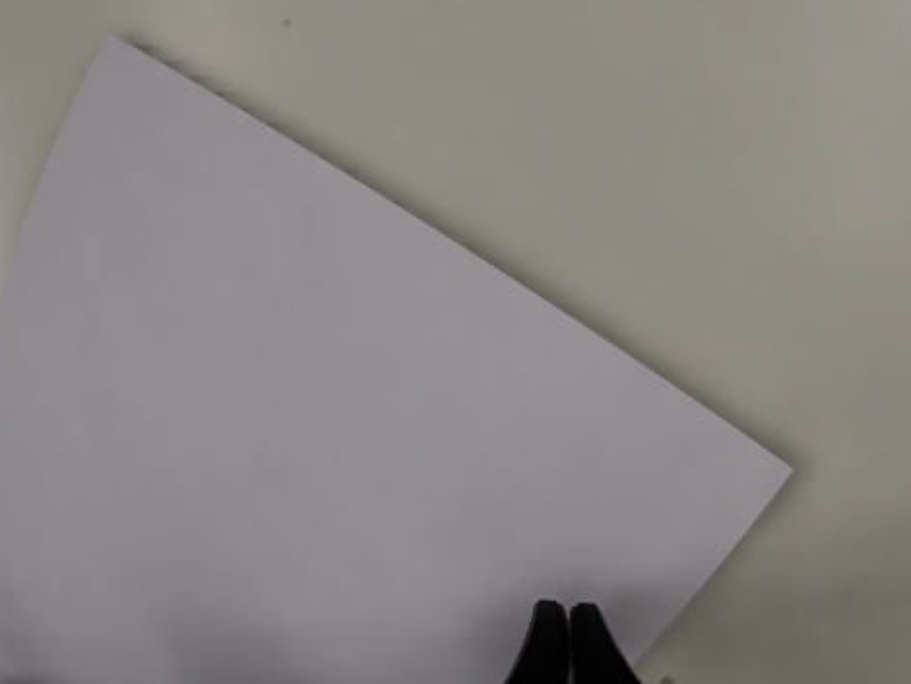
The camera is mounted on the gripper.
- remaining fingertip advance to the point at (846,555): 1.3 cm
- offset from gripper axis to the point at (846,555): right by 6.9 cm, up by 0.9 cm
